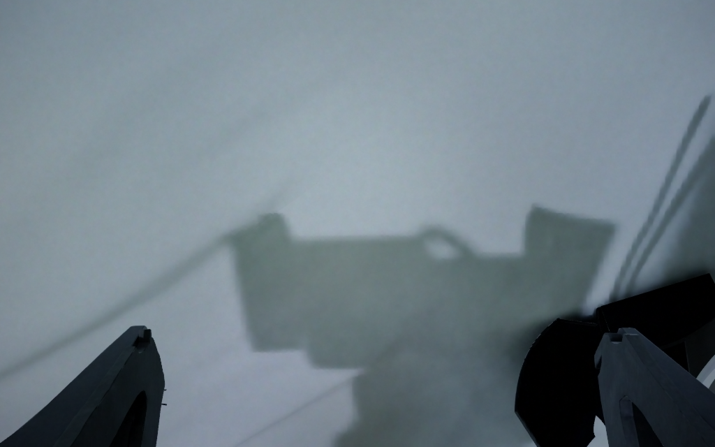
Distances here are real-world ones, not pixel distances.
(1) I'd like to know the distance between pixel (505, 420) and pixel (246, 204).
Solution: It comes to 25.0 centimetres.
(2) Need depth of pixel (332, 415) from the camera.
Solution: It's 37.1 centimetres away.
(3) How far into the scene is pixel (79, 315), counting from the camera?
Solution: It's 25.0 centimetres away.
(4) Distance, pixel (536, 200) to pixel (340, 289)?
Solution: I'd say 8.8 centimetres.
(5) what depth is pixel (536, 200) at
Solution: Approximately 25.0 centimetres.
